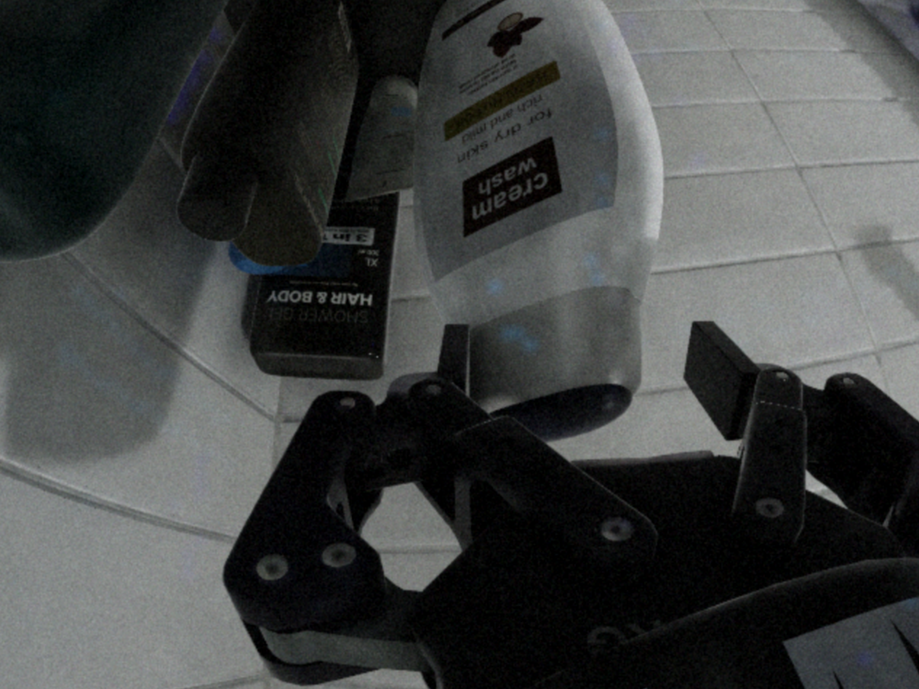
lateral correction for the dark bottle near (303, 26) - Left.
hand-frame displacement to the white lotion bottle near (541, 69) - 7 mm to the left, 89 mm up, 54 mm forward.
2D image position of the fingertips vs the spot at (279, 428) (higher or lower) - Higher.
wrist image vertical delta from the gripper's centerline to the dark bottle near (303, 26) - 112 mm up.
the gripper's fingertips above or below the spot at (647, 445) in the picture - Above.
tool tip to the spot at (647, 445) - 121 mm.
